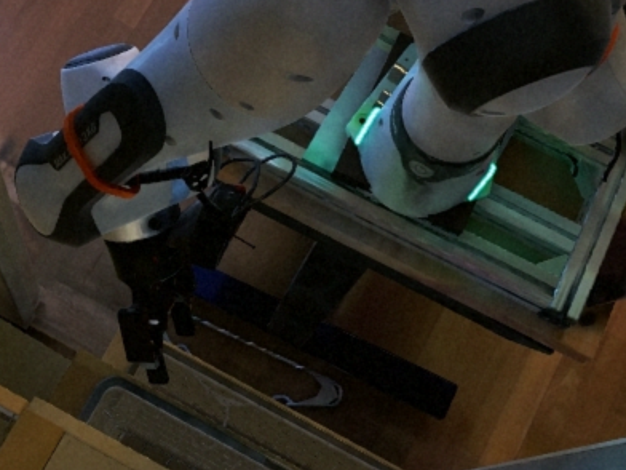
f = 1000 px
**Question:** Estimate depth: point (160, 122). Measure in m. Leave out the unit.
**Answer:** 0.67

**Question:** Estimate depth: the white hanger at (321, 397). Measure in m. Leave out the unit.
**Answer:** 2.02

**Question:** Estimate depth: point (50, 323). Measure in m. Leave out the unit.
**Answer:** 1.97

**Question:** Estimate depth: point (476, 344). Measure in m. Leave out the unit.
**Answer:** 2.12

